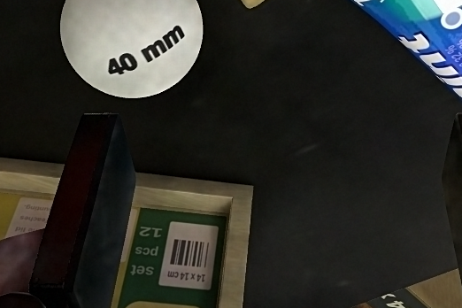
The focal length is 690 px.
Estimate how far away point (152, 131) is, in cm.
26.1
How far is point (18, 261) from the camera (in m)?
0.11
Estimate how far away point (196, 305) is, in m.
0.25
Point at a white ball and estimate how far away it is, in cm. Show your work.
Location: (142, 39)
Edges: (60, 28), (202, 28)
Apparent span = 202 − 60 = 142 px
Actual span ≈ 3.8 cm
Distance from the camera = focal length × actual span ÷ apparent span = 690 × 3.8 ÷ 142 = 18.5 cm
